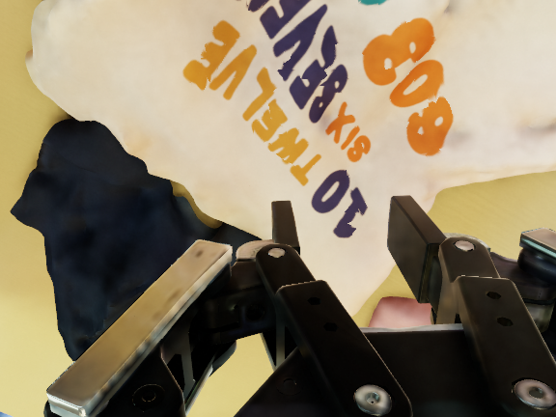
Q1. For pixel 234,270 and pixel 108,108, which is farther from the camera?
A1. pixel 108,108

Q2. What's the range from the camera to pixel 224,306?
A2. 11.8cm

Q3. Pixel 147,112: how much farther than pixel 398,330?
A3. 21.3cm

Q4. Of the two, pixel 199,412 and pixel 96,168, which one is farther back?
A4. pixel 199,412

